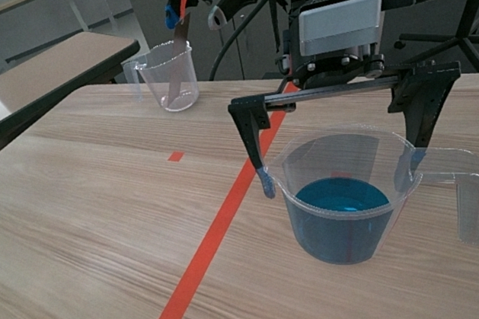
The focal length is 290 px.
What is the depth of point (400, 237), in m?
0.245
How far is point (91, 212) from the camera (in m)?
0.382
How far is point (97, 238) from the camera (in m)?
0.346
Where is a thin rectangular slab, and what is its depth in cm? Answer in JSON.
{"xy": [182, 34], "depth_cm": 41.4}
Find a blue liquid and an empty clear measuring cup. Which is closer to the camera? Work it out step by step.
Blue liquid: at (365, 190), depth ≈ 24.4 cm
Empty clear measuring cup: at (165, 74), depth ≈ 43.3 cm
Compare the depths: 24.4 < 43.3
Answer: blue liquid
